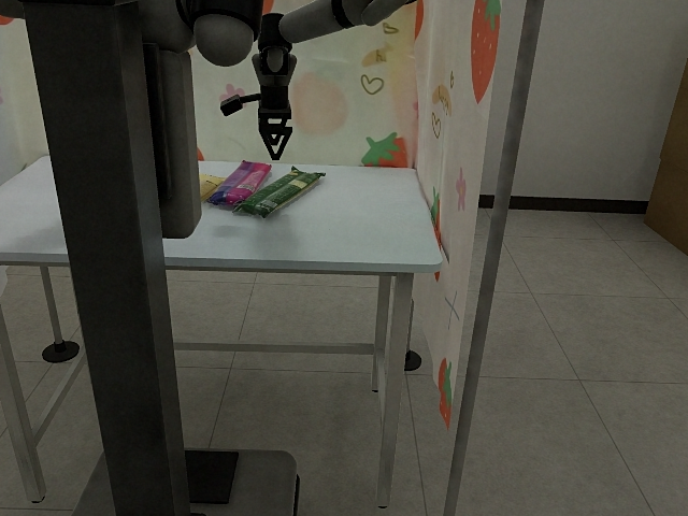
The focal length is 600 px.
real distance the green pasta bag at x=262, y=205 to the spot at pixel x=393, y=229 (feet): 1
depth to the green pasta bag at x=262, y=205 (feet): 4
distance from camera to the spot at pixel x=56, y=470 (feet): 5
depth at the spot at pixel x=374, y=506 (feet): 5
